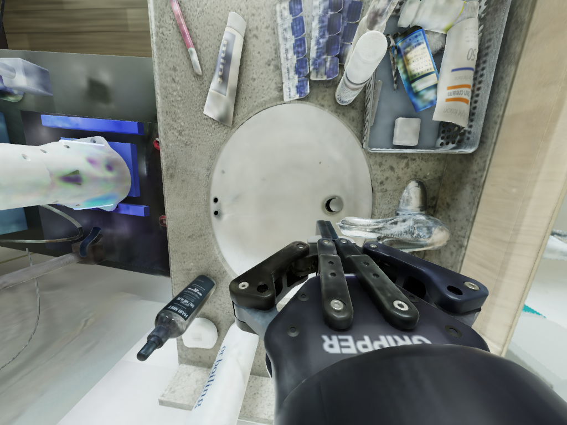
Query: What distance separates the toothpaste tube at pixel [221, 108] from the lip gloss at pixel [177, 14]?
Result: I get 16.4 cm.
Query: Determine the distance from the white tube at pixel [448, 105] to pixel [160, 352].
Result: 86.9 cm or so.
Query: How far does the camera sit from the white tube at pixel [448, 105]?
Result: 25.1 cm from the camera.
